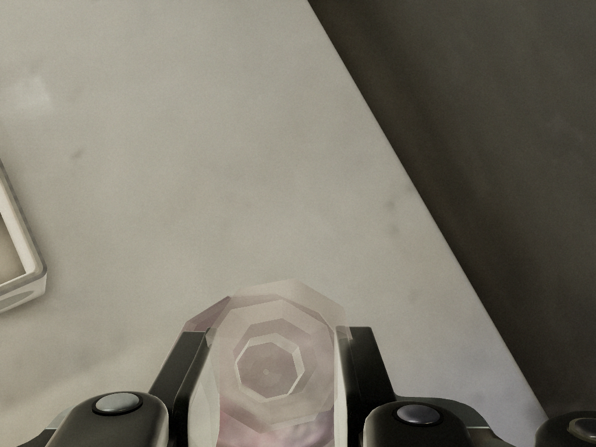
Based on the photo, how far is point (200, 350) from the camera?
0.10 m

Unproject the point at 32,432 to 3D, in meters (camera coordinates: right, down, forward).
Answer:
(-0.083, 0.066, 0.189)

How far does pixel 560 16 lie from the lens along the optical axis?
166mm

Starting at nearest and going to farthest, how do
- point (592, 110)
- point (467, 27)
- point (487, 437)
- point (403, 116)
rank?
1. point (487, 437)
2. point (592, 110)
3. point (467, 27)
4. point (403, 116)

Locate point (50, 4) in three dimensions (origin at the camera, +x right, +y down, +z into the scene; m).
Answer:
(-0.097, -0.086, 0.235)

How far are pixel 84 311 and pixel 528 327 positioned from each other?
171mm

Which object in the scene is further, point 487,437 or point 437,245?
point 437,245

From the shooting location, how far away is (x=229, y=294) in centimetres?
21.2

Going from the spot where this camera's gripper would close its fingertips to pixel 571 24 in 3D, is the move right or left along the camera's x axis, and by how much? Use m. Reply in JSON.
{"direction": "right", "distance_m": 0.078}

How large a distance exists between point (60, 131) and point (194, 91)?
0.169 ft

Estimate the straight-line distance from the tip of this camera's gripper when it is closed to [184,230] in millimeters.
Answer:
110

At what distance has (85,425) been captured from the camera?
66mm

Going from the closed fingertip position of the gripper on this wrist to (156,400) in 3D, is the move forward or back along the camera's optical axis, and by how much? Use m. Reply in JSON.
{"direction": "back", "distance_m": 0.044}

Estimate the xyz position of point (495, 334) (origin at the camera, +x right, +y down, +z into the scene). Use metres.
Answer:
(0.073, 0.041, 0.222)

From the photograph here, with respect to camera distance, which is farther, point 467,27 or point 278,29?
point 278,29

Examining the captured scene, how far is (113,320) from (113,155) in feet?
0.20

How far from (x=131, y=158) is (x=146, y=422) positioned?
6.59 inches

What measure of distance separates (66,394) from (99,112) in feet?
0.33

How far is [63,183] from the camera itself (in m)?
0.21

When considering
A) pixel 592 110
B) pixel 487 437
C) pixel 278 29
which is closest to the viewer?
pixel 487 437

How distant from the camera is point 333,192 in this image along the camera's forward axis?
230mm

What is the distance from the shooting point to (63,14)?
23.5 centimetres

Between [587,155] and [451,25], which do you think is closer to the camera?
[587,155]

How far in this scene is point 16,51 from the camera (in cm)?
22.7

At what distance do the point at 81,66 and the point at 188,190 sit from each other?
0.06 meters

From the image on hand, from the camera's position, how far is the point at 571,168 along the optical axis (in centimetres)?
18.6

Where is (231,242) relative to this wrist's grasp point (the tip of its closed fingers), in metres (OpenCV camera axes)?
(-0.021, -0.023, 0.101)
